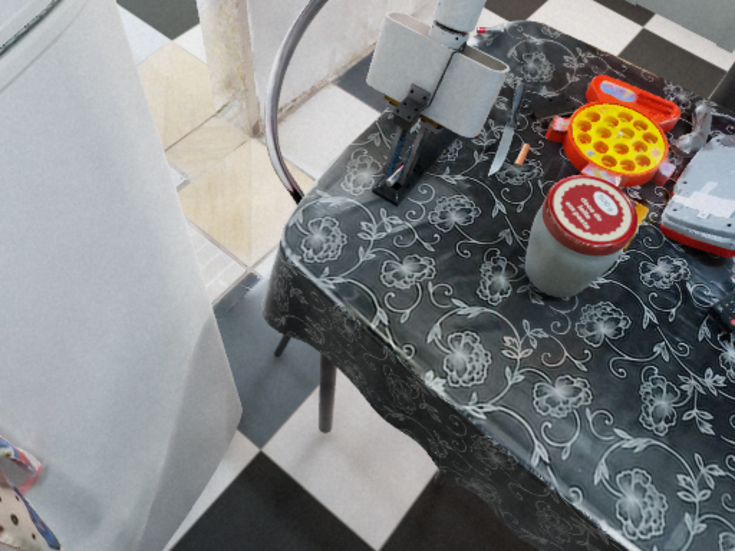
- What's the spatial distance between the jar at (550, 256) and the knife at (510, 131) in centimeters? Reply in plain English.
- The jar at (550, 256) and the knife at (510, 131) sit about 29.0 centimeters from each other.
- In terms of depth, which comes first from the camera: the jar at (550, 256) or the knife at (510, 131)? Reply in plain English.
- Of the jar at (550, 256) and the knife at (510, 131), the camera is closer to the jar.
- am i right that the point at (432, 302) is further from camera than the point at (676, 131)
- No
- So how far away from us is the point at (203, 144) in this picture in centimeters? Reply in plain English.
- The point at (203, 144) appears at a camera distance of 189.8 centimeters.
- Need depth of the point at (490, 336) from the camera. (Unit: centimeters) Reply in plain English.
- In this image, the depth of the point at (490, 336) is roughly 79.4 centimeters.
